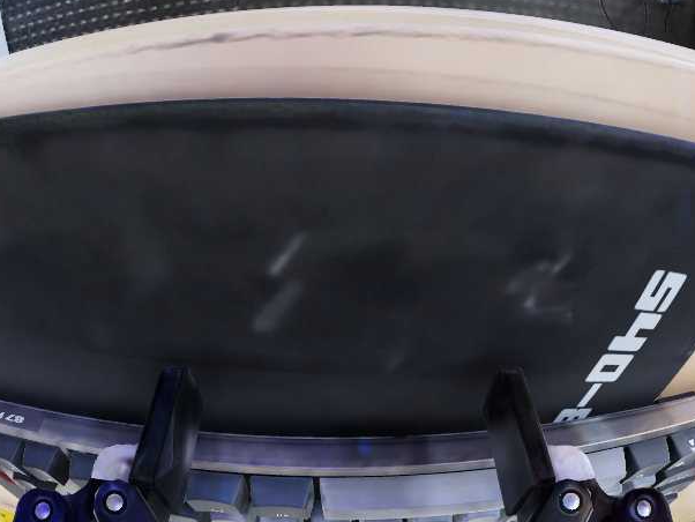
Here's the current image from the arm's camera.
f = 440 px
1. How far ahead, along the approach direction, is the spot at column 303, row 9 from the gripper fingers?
0.009m
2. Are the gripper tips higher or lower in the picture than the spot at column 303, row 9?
lower
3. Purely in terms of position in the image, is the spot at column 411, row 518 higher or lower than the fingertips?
lower
